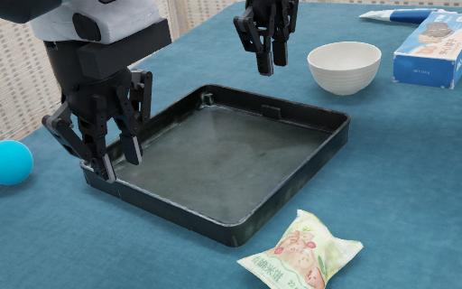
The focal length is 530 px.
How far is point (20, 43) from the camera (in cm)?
116.2
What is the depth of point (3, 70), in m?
1.14
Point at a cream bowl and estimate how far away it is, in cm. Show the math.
Position in the image: (328, 72)
Edge pixels: (310, 68), (378, 68)
Span in pixels = 378 - 310 = 68 px
Real span ≈ 10.6 cm
Depth = focal length × real span / span in pixels = 530 × 10.6 / 68 = 82.6 cm
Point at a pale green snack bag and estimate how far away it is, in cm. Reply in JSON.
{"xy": [296, 261], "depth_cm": 51.5}
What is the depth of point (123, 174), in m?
0.75
